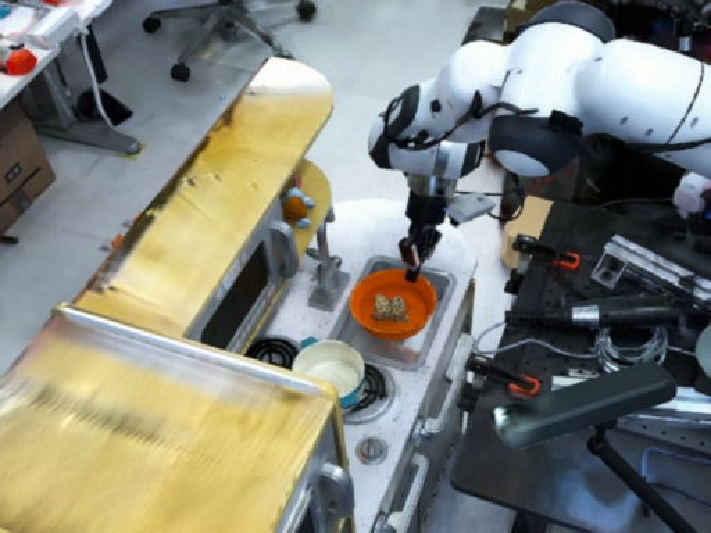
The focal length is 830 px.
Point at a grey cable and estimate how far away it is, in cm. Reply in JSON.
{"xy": [663, 340], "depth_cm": 122.2}
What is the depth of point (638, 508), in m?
1.082
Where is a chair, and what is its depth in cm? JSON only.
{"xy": [200, 38], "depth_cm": 315.2}
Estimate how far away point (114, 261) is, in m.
1.122
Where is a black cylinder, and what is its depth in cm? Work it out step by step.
Pixel: (643, 310)
Endpoints: (504, 310), (680, 310)
Size in pixels = 680 - 504 = 176 px
True size ≈ 25.3 cm
Depth = focal length · true size / size in pixels = 830 · 25.3 / 176 = 119.3 cm
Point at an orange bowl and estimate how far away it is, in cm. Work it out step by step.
Pixel: (360, 307)
Endpoints: (349, 305), (435, 305)
Size in pixels = 435 - 349 = 86 px
True size ≈ 15.7 cm
Depth = focal length · true size / size in pixels = 830 · 15.7 / 86 = 151.5 cm
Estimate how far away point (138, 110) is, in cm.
303.6
